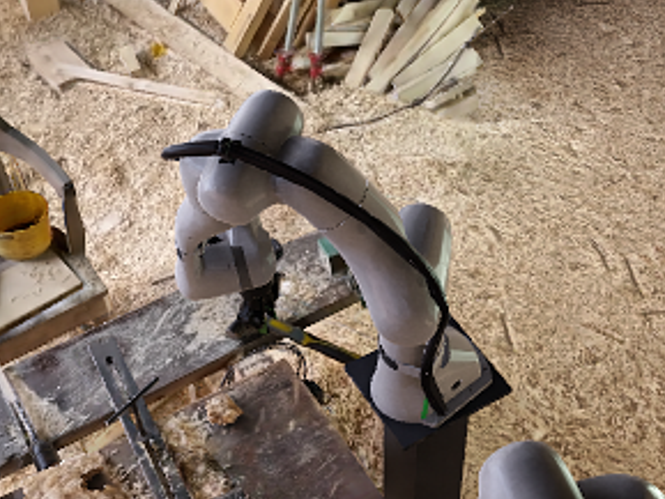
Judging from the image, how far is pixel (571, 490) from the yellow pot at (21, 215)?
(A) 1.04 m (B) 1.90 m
B
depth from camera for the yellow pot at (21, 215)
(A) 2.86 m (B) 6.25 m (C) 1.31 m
A
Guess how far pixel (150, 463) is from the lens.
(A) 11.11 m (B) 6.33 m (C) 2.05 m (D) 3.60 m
C
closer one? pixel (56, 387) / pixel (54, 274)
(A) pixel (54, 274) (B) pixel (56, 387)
B
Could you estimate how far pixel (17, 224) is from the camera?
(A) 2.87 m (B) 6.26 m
A
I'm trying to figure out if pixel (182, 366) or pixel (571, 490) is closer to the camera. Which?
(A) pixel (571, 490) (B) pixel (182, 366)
A
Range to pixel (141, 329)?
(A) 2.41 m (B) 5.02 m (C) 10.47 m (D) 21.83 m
A
